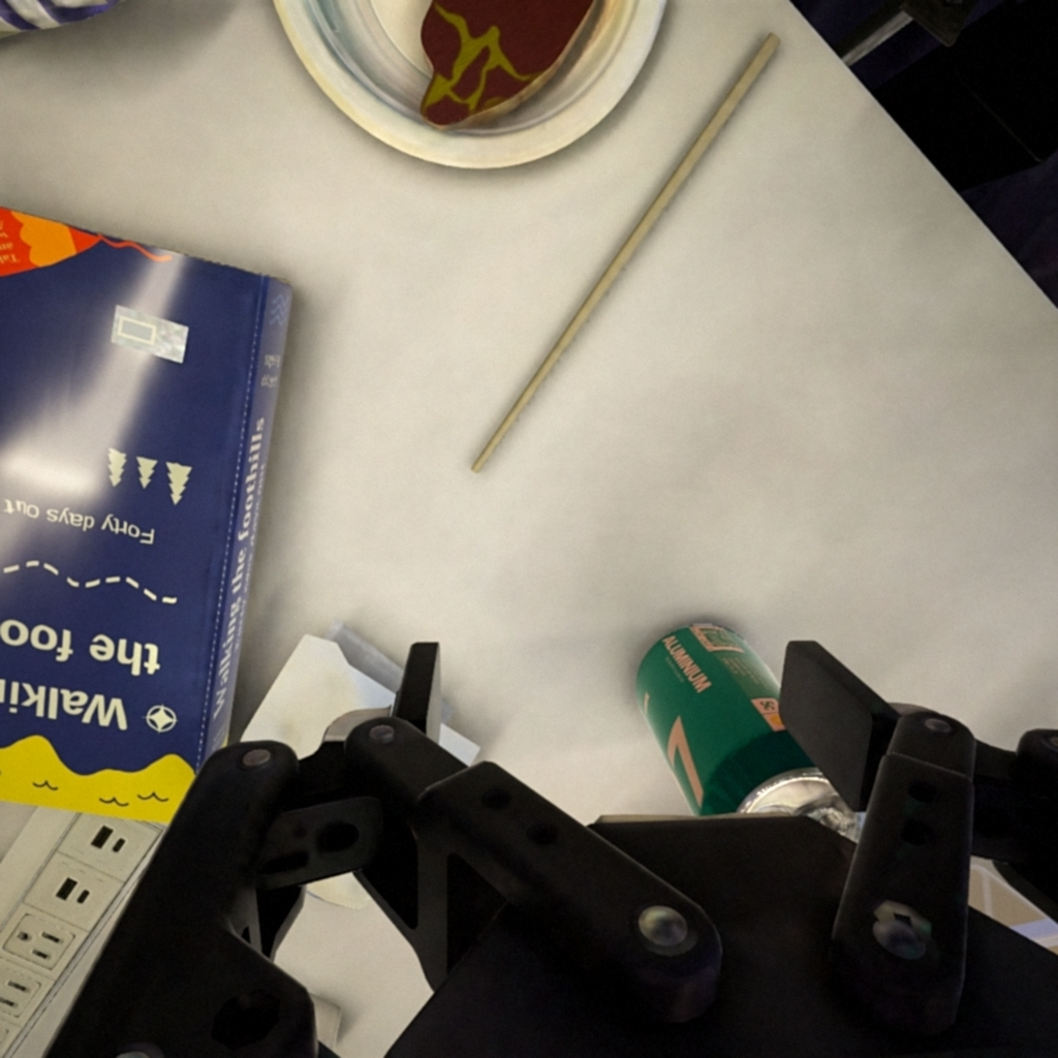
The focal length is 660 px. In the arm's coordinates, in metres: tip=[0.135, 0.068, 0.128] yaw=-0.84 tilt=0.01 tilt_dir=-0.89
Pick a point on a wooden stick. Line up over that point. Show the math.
Wooden stick: at (570, 332)
Where the gripper would land: (545, 514)
Gap right in the picture ≈ 0.007 m
Gap up in the picture ≈ 0.085 m
Picture right, in the arm's axes = (cos(yaw), sin(yaw)) = (cos(-0.84), sin(-0.84)) = (0.667, -0.745)
Picture up, in the arm's axes = (-sin(yaw), cos(yaw)) = (0.745, 0.667)
Move = gap right × picture right + gap up × picture up = 0.007 × (0.667, -0.745) + 0.085 × (0.745, 0.667) = (0.068, 0.051) m
New position = tip + move = (0.135, 0.068) + (0.068, 0.051) = (0.203, 0.119) m
Distance to move = √(0.068² + 0.051²) = 0.085 m
Lined up before moving (within 0.02 m)? 0.085 ≥ 0.02, so no
